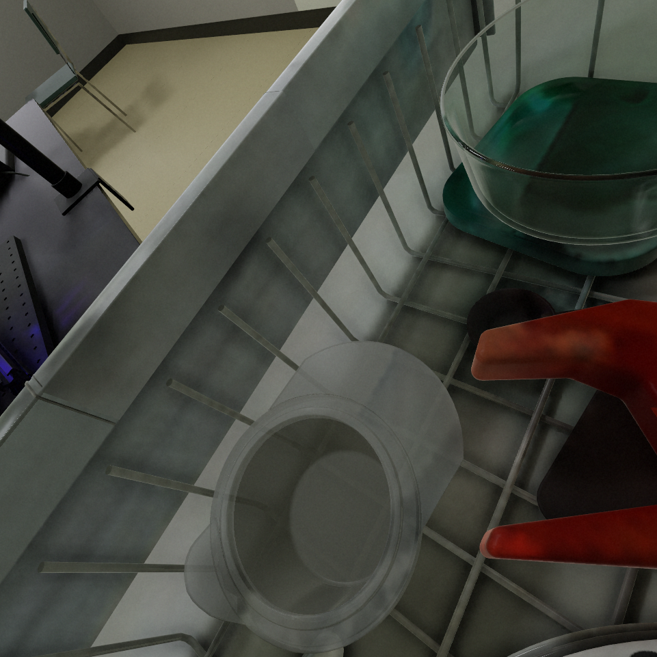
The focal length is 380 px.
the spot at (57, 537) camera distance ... 5.9 in.
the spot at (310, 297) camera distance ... 8.8 in.
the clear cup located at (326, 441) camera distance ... 7.8 in.
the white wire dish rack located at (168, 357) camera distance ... 6.4 in.
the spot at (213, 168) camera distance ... 5.6 in.
